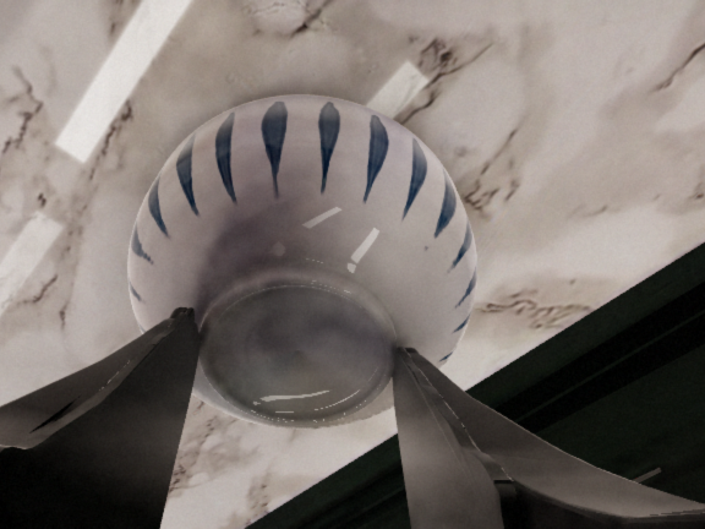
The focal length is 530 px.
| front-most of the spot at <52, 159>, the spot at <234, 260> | the spot at <234, 260> |
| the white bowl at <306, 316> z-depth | 14.0 cm |
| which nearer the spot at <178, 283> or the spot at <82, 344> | the spot at <178, 283> |
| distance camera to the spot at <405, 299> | 14.3 cm |
